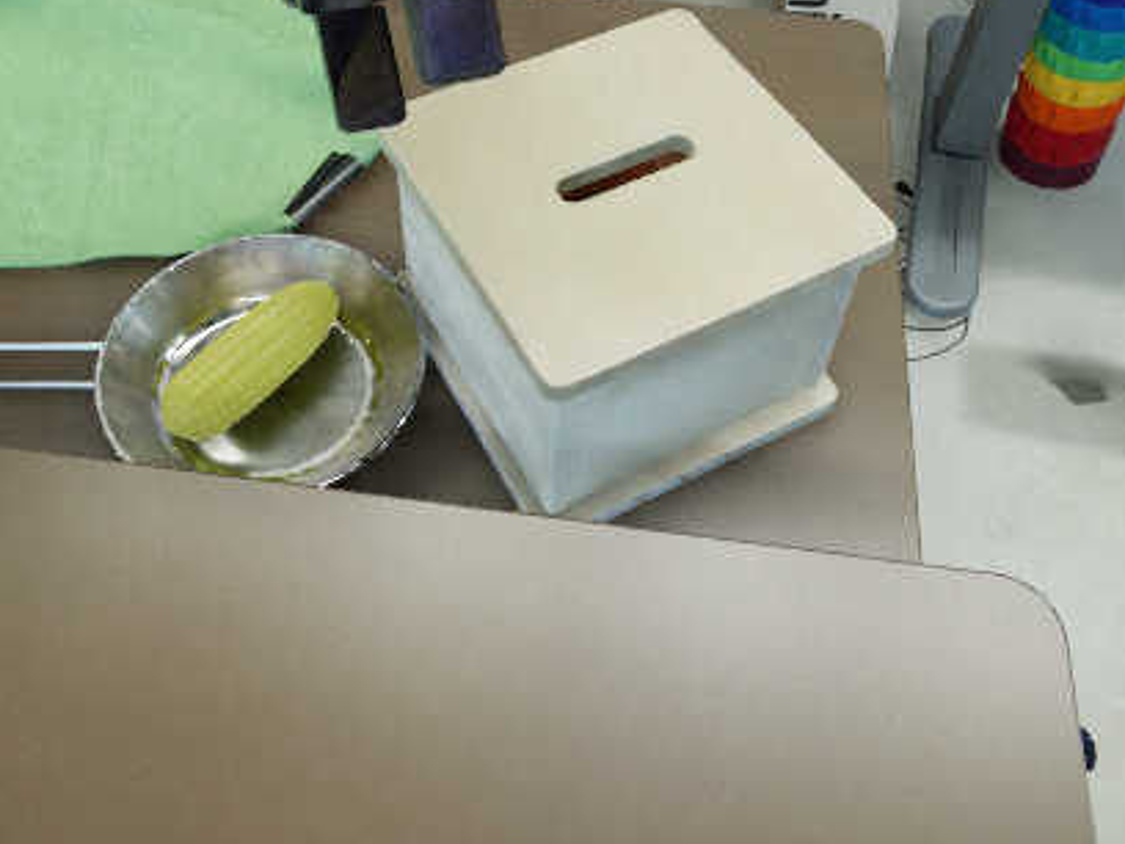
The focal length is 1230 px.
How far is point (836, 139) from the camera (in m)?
0.64
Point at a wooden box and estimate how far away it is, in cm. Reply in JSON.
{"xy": [726, 321], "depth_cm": 42.8}
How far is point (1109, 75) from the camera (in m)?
1.41
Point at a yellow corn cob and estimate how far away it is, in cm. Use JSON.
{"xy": [235, 373], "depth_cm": 50.5}
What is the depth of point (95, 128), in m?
0.63
